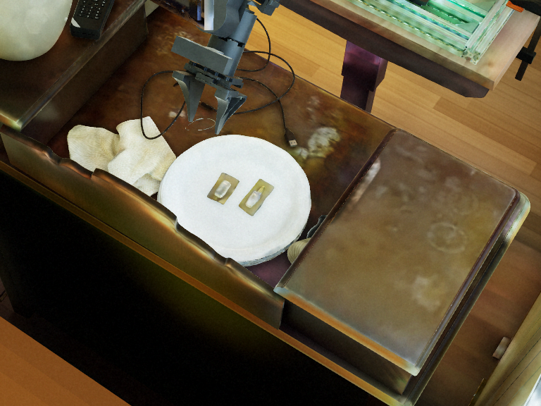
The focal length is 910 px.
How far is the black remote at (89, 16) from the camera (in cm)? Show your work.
Real size ≈ 5.8 cm
Endpoints: (74, 11), (105, 22)
Size in the image = √((105 - 74)² + (22 - 11)²) = 33 px
Distance = focal length × real size / size in the image = 910 × 5.8 / 33 = 159.9 cm
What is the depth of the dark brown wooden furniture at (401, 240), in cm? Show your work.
Real size ≈ 38.6 cm
Endpoints: (332, 353), (454, 156)
Size in the image = √((454 - 332)² + (353 - 156)²) = 232 px
Distance = focal length × real size / size in the image = 910 × 38.6 / 232 = 151.4 cm
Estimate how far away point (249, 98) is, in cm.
171.2
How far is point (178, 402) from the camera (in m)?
2.134
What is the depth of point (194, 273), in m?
1.485
